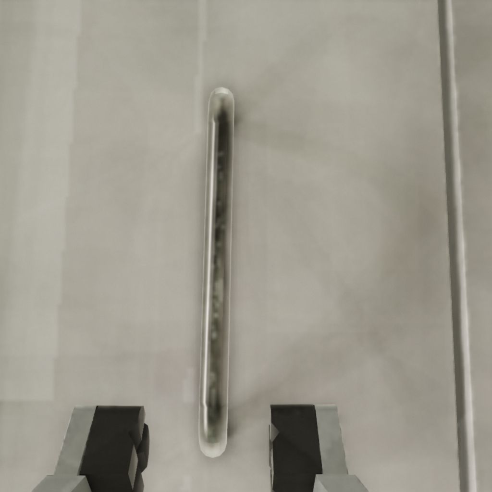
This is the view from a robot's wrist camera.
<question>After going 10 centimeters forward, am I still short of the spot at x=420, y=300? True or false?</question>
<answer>false</answer>
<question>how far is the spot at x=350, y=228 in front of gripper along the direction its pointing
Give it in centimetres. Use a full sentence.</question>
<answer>Along the gripper's pointing direction, the spot at x=350, y=228 lies ahead of the fingertips by 7.2 centimeters.</answer>
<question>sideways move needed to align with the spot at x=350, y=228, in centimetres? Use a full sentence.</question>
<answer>Measured left/right from the fingertips, the spot at x=350, y=228 sits 4.4 centimeters right.</answer>
